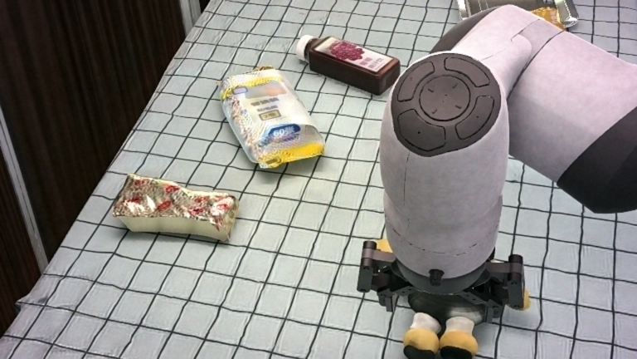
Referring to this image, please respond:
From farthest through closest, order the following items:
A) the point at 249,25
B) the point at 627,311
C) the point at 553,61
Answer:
the point at 249,25 > the point at 627,311 > the point at 553,61

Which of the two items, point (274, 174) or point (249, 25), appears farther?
point (249, 25)

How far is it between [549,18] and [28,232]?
0.795m

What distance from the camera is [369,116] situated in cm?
122.1

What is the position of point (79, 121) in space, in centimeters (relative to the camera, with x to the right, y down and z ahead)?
(-35.5, -8.5, 133.1)

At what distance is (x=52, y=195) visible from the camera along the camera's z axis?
132.1 centimetres

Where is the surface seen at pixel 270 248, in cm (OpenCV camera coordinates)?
(-5.5, 7.9, 103.1)

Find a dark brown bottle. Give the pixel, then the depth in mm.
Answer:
(354,56), 1269 mm

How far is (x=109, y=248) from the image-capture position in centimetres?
104.2

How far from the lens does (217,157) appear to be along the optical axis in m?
1.166

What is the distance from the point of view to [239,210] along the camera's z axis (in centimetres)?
108.4

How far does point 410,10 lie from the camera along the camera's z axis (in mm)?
1438

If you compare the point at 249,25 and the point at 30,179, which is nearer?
the point at 30,179

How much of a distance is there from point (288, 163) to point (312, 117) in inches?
4.06

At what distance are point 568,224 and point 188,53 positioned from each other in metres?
0.632

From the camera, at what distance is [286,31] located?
140.1cm

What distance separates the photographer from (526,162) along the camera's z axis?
2.088 ft

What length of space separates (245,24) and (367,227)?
511 millimetres
